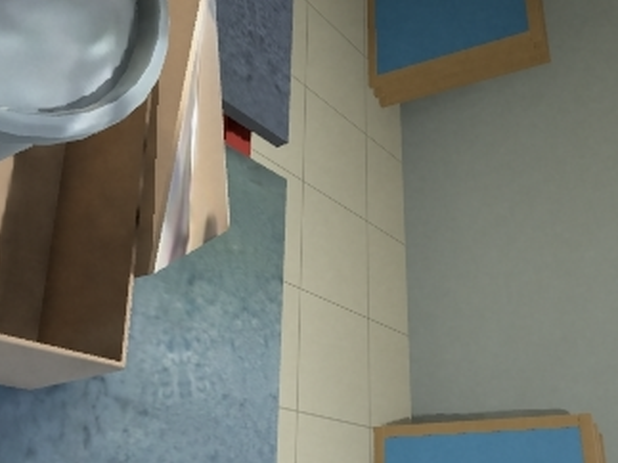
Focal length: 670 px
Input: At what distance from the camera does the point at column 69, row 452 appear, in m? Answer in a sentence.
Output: From the lens, the point at column 69, row 452 is about 0.484 m away.
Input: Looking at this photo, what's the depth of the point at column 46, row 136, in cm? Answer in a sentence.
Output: Looking through the camera, the point at column 46, row 136 is about 28.7 cm away.
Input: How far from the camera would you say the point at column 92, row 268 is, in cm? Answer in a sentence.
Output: The estimated depth of the point at column 92, row 268 from the camera is 46.2 cm.
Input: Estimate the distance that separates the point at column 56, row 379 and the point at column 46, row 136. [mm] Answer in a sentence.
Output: As the crow flies, the point at column 56, row 379 to the point at column 46, row 136 is 213 mm.
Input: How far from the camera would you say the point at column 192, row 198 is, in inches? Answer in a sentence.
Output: The estimated depth of the point at column 192, row 198 from the camera is 19.7 in.
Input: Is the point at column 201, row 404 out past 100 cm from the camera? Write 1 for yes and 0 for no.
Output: 0
